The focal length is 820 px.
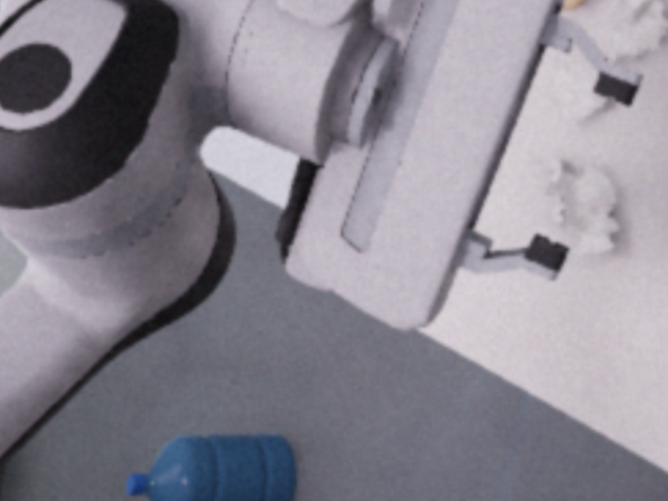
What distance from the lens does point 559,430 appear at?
1.764 meters

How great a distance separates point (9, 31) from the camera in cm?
34.9

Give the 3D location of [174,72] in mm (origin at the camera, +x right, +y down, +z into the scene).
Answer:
(-67, -76, 359)

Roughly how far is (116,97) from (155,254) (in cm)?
8.9

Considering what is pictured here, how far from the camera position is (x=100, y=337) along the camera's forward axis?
439mm

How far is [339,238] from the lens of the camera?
0.392m

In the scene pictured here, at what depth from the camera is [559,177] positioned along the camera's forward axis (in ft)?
2.703

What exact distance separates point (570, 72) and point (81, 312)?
1.877 ft

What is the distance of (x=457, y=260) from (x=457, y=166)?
0.045 m

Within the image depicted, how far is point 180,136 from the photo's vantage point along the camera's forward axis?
1.229 ft

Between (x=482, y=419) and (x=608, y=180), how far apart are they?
129.8 centimetres

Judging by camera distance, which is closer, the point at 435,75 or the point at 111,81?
the point at 111,81

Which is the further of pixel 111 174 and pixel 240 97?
pixel 240 97

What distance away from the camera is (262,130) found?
0.384 metres

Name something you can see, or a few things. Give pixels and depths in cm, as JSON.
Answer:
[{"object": "white crumpled tissue", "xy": [578, 194], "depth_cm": 79.3}]

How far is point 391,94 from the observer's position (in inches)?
14.65

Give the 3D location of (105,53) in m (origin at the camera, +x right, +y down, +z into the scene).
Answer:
(-0.090, -0.079, 0.341)
